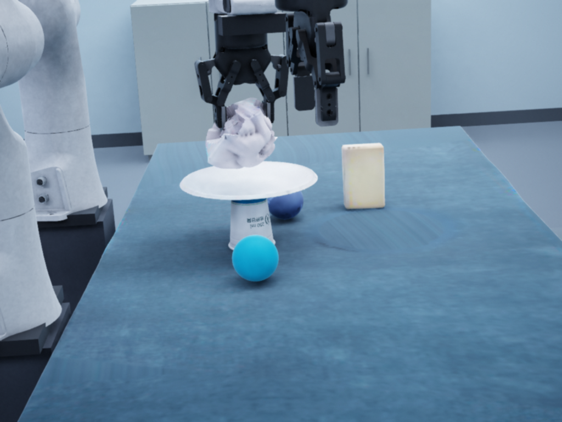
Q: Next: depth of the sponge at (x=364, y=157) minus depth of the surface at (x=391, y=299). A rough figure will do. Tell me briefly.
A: The sponge at (x=364, y=157) is farther by 36 centimetres.
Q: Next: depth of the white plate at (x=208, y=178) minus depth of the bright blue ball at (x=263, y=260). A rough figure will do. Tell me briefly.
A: Around 19 centimetres deeper.
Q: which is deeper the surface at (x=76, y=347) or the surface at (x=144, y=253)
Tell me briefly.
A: The surface at (x=144, y=253), it's more distant.
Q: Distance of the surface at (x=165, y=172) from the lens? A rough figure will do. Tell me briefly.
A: 186 centimetres from the camera.
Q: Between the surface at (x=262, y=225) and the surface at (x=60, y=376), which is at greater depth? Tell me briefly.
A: It's the surface at (x=262, y=225).
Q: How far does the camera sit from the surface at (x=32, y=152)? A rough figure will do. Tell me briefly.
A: 154 centimetres, roughly.
